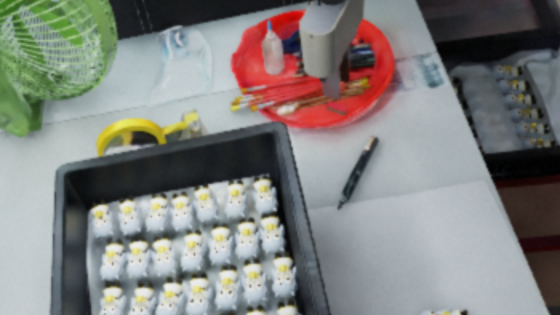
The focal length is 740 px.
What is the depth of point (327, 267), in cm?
101.3
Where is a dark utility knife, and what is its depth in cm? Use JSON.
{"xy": [373, 141], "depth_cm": 112.2}
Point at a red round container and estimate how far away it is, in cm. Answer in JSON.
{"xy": [368, 35], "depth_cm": 125.5}
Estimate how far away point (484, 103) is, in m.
1.436
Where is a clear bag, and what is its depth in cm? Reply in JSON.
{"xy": [184, 63], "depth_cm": 130.5}
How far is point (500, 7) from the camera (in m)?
2.141
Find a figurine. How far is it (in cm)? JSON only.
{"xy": [255, 285], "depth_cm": 88.4}
